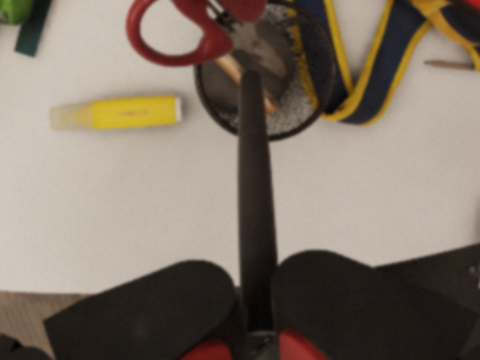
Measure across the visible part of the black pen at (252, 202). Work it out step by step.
Physical size: about 1.4 cm
Edges: (237, 203), (274, 201)
Apparent size = sqrt((274 - 237)^2 + (203 - 201)^2) = 37 px
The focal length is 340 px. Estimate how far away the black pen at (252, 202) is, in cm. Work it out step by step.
Distance = focal length * physical size / apparent size = 340 * 1.4 / 37 = 12.9 cm
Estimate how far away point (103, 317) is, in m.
0.078
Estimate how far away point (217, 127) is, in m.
0.303
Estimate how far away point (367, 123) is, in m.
0.323
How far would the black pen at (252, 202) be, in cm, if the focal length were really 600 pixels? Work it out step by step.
Distance = focal length * physical size / apparent size = 600 * 1.4 / 37 = 22.7 cm
